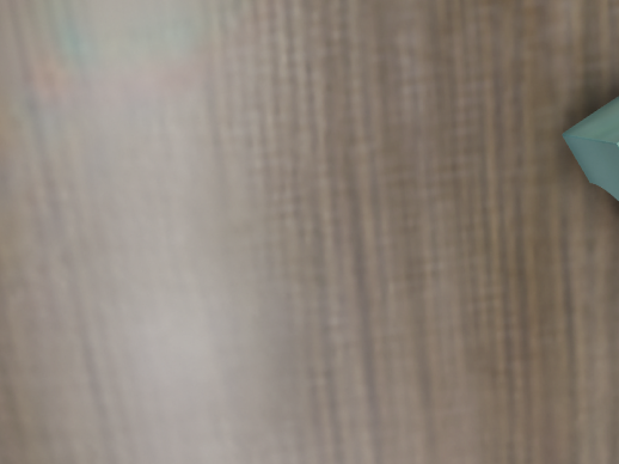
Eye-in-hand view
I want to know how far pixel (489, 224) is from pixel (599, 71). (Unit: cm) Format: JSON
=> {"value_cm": 4.1}
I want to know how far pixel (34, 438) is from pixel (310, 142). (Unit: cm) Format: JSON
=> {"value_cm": 9.7}
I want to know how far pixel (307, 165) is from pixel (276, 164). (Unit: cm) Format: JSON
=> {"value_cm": 0.7}
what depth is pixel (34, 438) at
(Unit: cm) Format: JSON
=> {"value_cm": 23.8}
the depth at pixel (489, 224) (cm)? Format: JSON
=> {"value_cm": 24.4}
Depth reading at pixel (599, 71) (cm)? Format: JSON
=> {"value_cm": 24.1}
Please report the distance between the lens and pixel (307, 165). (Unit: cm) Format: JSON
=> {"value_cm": 23.6}
